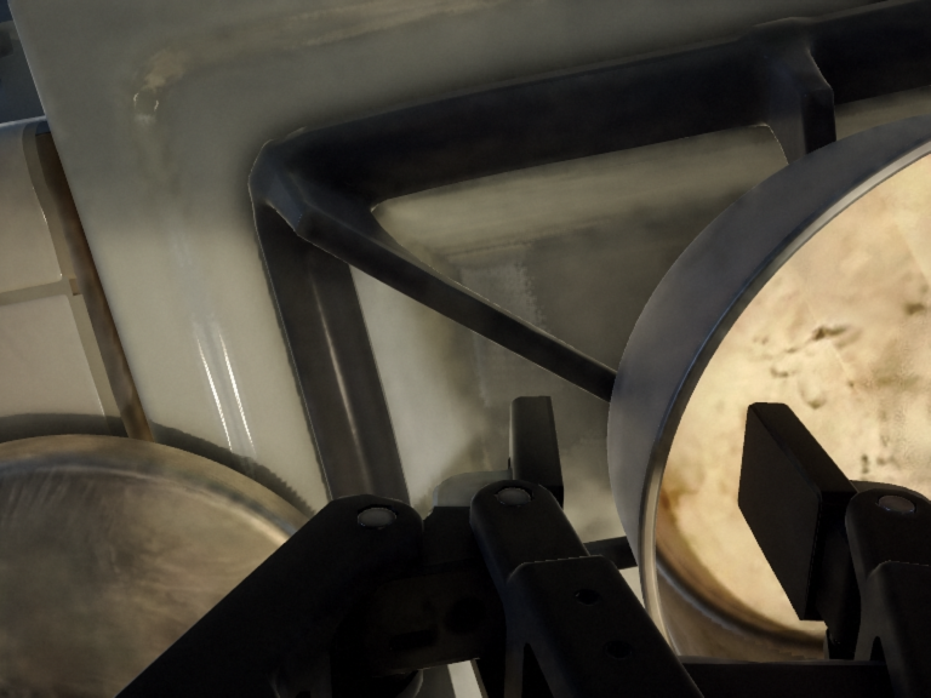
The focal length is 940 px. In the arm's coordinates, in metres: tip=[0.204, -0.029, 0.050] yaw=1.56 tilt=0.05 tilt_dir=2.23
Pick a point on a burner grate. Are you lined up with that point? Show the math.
Burner grate: pixel (781, 81)
Spot straight below the gripper: (571, 297)
Gap right in the picture ≈ 0.039 m
Gap up in the picture ≈ 0.063 m
Picture right, in the arm's axes = (cos(yaw), sin(yaw)) = (cos(1.56), sin(1.56)) = (0.011, 1.000)
Picture up, in the arm's axes = (-sin(yaw), cos(yaw)) = (-1.000, 0.011)
Move = gap right × picture right + gap up × picture up = 0.039 × (0.011, 1.000) + 0.063 × (-1.000, 0.011) = (-0.063, 0.040) m
Target = tip + move = (0.204, -0.029) + (-0.063, 0.040) = (0.141, 0.011) m
Length of the move = √((-0.063)² + 0.040²) = 0.075 m
Lined up (within 0.02 m)? 0.075 ≥ 0.02, so no
